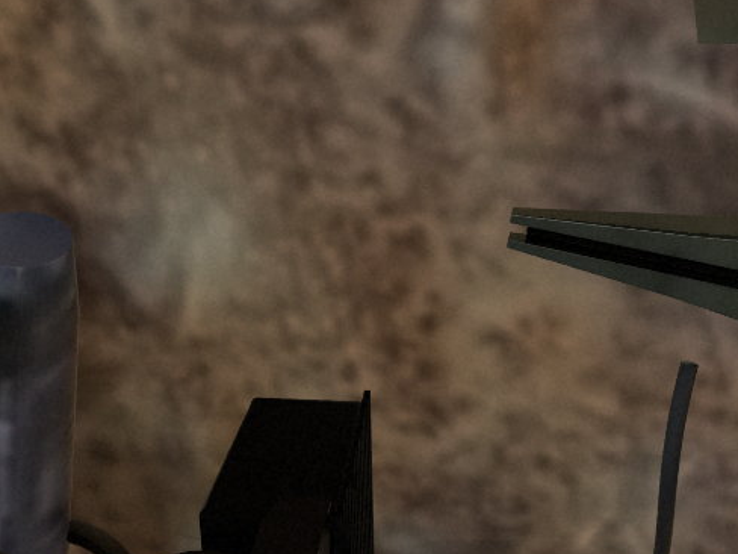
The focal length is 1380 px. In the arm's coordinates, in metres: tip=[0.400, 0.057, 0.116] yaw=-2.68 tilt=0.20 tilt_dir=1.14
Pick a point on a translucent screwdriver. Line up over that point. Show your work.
Translucent screwdriver: at (5, 300)
Going straight down, the gripper lands at: (716, 147)
Error right in the picture ~ -0.085 m
Error up in the picture ~ -0.021 m
Picture right, in the arm's axes = (cos(yaw), sin(yaw)) = (cos(-2.68), sin(-2.68)) = (-0.895, -0.445)
Picture up, in the arm's axes = (-sin(yaw), cos(yaw)) = (0.445, -0.895)
Move = error right * picture right + error up * picture up = -0.085 * (-0.895, -0.445) + (-0.021) * (0.445, -0.895) = (0.067, 0.057) m
Goal = tip + move = (0.400, 0.057) + (0.067, 0.057) = (0.467, 0.114) m
Length of the move = sqrt(0.067**2 + 0.057**2) = 0.088 m
Lined up to begin with (within 0.02 m)? 0.088 >= 0.02, so no
